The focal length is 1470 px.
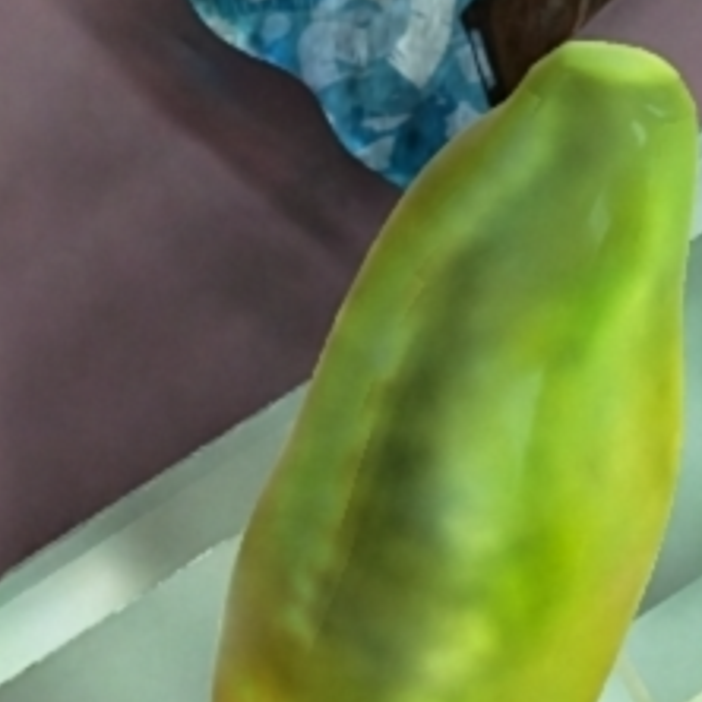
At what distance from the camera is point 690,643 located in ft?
0.58

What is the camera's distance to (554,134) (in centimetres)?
9.6

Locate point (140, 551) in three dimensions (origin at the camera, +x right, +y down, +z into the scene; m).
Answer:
(-0.020, 0.019, 0.137)

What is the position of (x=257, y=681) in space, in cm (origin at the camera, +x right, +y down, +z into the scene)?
(-0.8, 2.9, 12.5)

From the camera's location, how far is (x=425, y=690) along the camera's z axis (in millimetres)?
114

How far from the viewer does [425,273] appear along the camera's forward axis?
4.06 inches

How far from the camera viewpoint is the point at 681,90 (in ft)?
0.32

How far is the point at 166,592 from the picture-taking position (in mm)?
191

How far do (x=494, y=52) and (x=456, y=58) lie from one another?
0.01 m

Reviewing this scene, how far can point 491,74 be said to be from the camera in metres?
0.37

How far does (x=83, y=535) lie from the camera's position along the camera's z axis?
13.7cm
